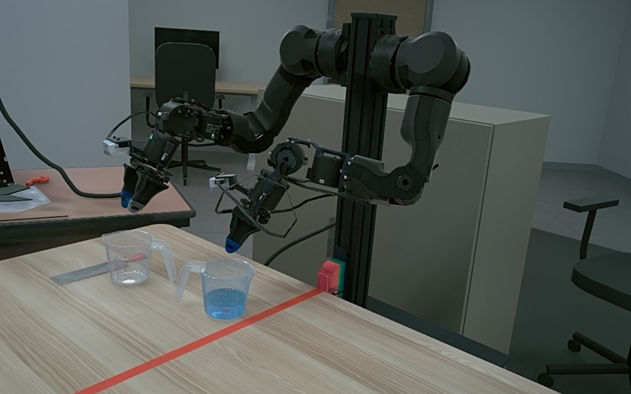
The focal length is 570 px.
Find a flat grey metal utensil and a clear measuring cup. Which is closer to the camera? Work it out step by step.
Flat grey metal utensil: pixel (96, 270), depth ≈ 117.0 cm
Clear measuring cup: pixel (228, 298), depth ≈ 98.6 cm
Depths: 98.6 < 117.0
Closer: clear measuring cup
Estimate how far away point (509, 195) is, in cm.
168.9
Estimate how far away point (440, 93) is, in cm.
96.5
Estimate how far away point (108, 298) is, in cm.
106.1
